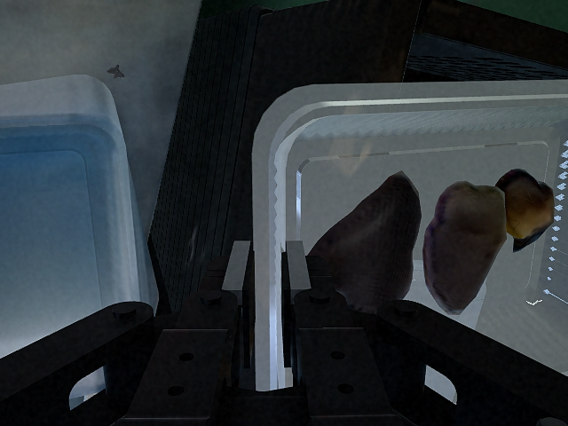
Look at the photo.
Between the loose mushroom at <526, 225> and pixel <83, 122>, which is at greater depth?
=> pixel <83, 122>
Pixel <236, 287> and pixel <534, 375>: which of them is farther from the lens?
=> pixel <236, 287>
Need depth of pixel <338, 361> from the camera. (Unit: meters) Leave out the unit.
=> 0.085
distance camera pixel <437, 216>
(Unit: meters) Leave out the unit.
=> 0.204
Estimate the distance that separates pixel <530, 205> and pixel <83, 122>. (Unit: meters) Leave out the unit.
=> 0.222
How far away does pixel <530, 205> sit from the point where this was shot, in meters? Leave out the unit.
=> 0.211
